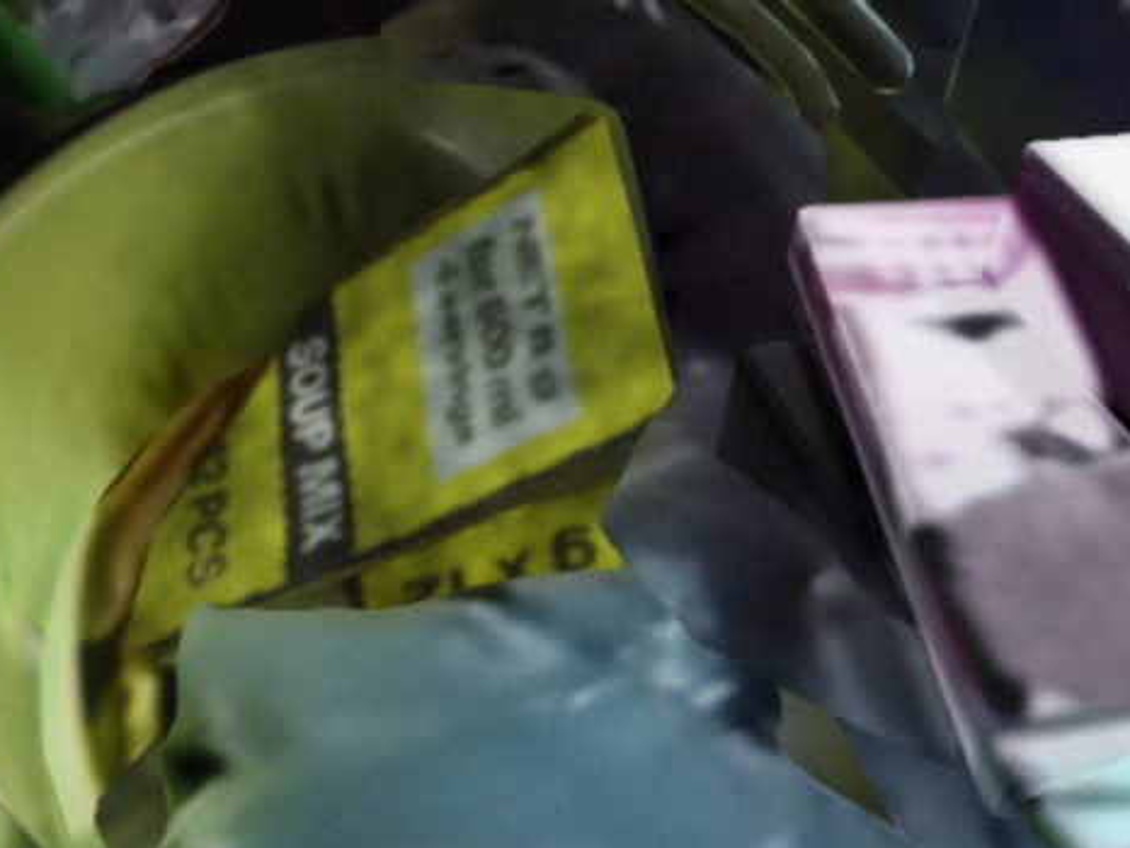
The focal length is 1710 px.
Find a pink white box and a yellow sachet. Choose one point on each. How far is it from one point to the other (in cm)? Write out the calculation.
Pink white box: at (1060, 616), depth: about 20.0 cm
Yellow sachet: at (534, 367), depth: about 30.8 cm
Difference across the image: about 8.0 cm
Depth difference = 30.8 - 20.0 = 10.8 cm
Distance = sqrt(difference across the image^2 + depth difference^2) = sqrt(8.0^2 + 10.8^2) = 13.4 cm
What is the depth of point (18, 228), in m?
0.314
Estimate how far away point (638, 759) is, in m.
0.182
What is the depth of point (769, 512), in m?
0.230
